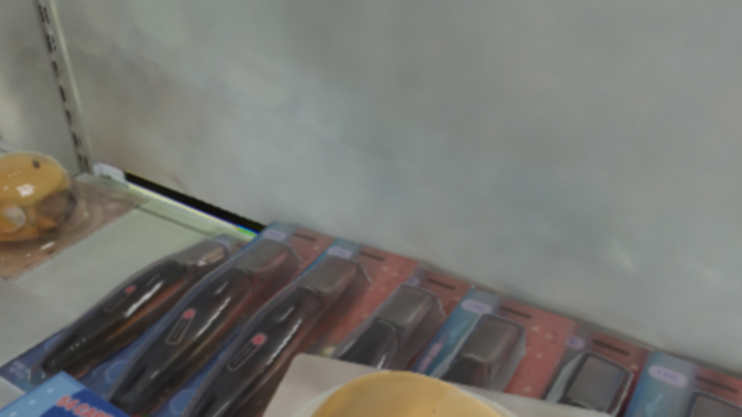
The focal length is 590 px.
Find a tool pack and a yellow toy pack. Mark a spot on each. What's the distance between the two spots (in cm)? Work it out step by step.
Tool pack: pixel (183, 329), depth: about 35.7 cm
Yellow toy pack: pixel (4, 205), depth: about 49.3 cm
Difference across the image: about 21.5 cm
Depth difference = 49.3 - 35.7 = 13.6 cm
Straight-line distance = sqrt(difference across the image^2 + depth difference^2) = sqrt(21.5^2 + 13.6^2) = 25.4 cm
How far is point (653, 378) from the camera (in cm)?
33.3
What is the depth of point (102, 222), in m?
0.566
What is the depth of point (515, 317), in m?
0.377
